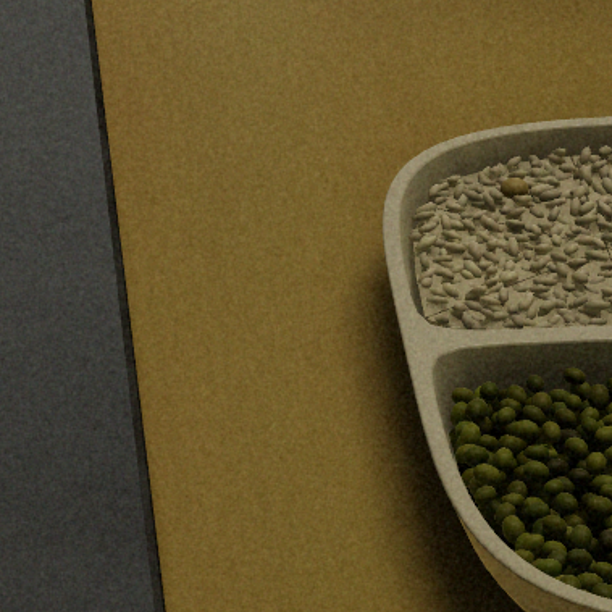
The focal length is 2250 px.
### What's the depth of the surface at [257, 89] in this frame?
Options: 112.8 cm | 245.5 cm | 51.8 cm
51.8 cm

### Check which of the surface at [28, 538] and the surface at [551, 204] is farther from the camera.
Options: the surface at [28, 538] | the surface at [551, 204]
the surface at [28, 538]

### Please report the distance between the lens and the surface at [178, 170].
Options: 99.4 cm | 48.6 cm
48.6 cm

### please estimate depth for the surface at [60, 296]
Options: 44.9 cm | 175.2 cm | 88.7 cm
175.2 cm

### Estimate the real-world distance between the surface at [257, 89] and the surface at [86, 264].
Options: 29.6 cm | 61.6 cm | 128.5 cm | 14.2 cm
128.5 cm

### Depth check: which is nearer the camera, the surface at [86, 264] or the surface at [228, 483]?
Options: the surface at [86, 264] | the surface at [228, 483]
the surface at [228, 483]

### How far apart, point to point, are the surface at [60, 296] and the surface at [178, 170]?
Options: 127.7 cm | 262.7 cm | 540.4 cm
127.7 cm

